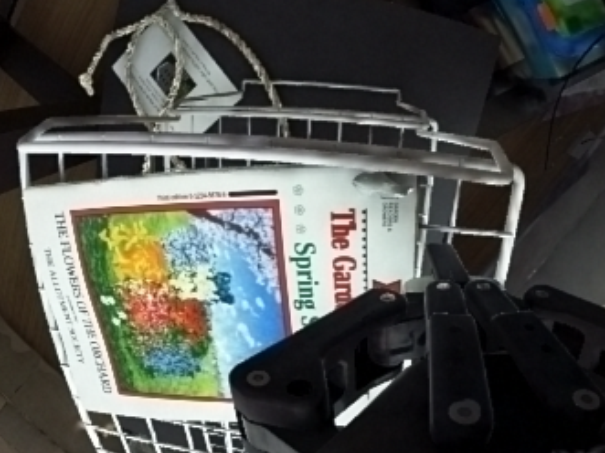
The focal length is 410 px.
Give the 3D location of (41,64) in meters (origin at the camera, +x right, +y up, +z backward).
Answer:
(-0.752, 0.453, -0.930)

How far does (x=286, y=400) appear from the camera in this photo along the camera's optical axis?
7.7 centimetres

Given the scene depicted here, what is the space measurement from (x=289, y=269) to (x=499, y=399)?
4.30 inches

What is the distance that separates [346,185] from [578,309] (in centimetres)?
9.4

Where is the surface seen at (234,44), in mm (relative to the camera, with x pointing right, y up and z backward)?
(-96, 243, -507)

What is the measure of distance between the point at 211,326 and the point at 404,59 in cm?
43.4

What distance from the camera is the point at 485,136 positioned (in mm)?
915

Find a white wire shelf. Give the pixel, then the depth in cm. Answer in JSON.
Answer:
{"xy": [61, 145], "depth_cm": 15.6}

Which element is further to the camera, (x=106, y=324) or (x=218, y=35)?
(x=218, y=35)

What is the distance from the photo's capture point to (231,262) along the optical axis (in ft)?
0.565

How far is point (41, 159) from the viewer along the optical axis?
0.736 meters

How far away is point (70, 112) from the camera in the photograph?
0.773 metres

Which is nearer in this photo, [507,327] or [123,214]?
[507,327]

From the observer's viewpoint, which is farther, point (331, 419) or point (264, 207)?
point (264, 207)

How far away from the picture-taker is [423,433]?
0.067 m

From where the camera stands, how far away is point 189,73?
52.5cm

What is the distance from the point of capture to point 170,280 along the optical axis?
17.9 cm

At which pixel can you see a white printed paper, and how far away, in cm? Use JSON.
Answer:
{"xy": [152, 97], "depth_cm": 54.2}

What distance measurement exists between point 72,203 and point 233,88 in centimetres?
39.1
